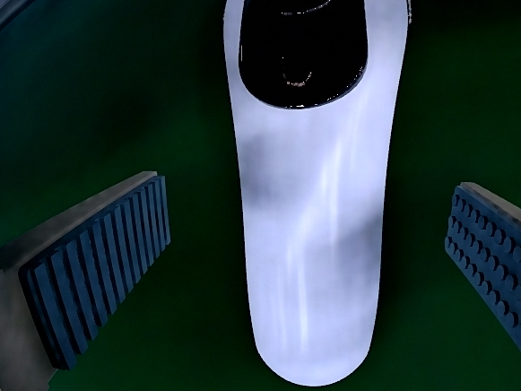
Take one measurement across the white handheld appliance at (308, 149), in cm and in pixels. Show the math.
Physical span ≈ 4.7 cm
Opposite edges: (235, 141), (387, 159)
Span in the image = sqrt((387 - 235)^2 + (159 - 141)^2) = 153 px
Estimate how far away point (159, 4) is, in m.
0.191
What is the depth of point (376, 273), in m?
0.107
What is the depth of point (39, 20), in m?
0.229
